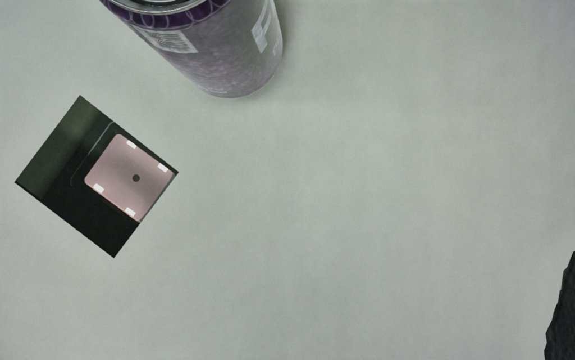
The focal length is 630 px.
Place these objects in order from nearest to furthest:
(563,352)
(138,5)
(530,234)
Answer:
(563,352)
(138,5)
(530,234)

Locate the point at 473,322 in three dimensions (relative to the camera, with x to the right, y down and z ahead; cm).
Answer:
(9.9, 7.6, 33.3)

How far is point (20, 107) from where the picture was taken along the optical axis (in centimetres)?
35.0

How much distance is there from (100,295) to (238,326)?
78 millimetres

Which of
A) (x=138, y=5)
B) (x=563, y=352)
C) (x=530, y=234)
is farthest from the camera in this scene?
(x=530, y=234)

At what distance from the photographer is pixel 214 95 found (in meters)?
0.335

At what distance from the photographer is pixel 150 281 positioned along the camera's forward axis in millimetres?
343

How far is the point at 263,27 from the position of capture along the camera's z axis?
25.4 cm

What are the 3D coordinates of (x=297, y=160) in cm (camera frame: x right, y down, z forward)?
(0.5, -1.1, 34.1)

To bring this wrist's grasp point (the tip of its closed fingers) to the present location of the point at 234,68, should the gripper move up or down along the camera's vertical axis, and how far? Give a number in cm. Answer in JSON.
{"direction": "up", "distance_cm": 6.7}

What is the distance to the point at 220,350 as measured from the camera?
340 millimetres

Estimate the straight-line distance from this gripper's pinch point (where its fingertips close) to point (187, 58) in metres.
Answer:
0.162

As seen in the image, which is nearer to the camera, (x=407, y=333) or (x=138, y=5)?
(x=138, y=5)

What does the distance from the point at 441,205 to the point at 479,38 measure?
91 millimetres

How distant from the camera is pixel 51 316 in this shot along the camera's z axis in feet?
1.134

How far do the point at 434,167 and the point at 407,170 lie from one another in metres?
0.014

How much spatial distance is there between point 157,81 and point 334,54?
0.098 m

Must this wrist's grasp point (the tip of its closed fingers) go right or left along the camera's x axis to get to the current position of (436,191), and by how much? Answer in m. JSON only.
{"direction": "right", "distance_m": 0.084}

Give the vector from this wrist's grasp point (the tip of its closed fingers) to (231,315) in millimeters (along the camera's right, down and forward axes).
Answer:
(-26, 55, 246)

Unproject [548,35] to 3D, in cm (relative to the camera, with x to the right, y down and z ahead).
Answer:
(13.9, -7.7, 33.5)

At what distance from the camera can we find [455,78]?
337 millimetres

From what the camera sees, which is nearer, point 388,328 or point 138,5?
point 138,5

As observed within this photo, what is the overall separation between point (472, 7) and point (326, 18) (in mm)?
78

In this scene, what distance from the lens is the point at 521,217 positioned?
0.333 meters

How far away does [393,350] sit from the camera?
335 mm

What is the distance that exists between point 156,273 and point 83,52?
0.422ft
